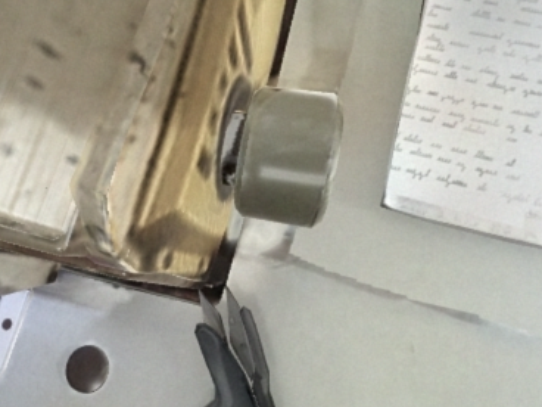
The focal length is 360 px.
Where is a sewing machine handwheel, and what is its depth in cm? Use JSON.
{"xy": [277, 161], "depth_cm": 14.0}
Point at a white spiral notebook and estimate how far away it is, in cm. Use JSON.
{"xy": [530, 136], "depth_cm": 19.9}
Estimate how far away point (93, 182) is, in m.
0.096
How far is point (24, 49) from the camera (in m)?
0.085
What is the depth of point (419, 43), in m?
0.223
